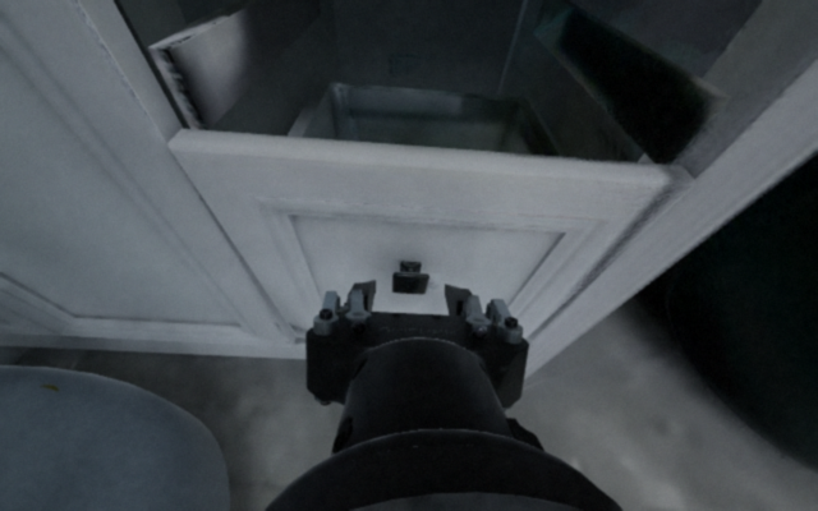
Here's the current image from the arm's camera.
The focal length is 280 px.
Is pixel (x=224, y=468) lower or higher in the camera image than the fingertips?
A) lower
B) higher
A) lower

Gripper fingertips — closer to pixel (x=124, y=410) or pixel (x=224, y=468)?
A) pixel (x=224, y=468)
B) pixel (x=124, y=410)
B) pixel (x=124, y=410)

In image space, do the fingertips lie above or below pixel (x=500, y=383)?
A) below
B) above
B) above

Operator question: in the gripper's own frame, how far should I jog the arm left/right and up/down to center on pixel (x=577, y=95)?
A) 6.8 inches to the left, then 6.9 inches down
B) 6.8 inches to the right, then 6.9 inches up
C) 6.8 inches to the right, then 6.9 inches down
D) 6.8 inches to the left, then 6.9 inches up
B) 6.8 inches to the right, then 6.9 inches up

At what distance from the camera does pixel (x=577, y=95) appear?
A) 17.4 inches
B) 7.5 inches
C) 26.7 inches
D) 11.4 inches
D) 11.4 inches

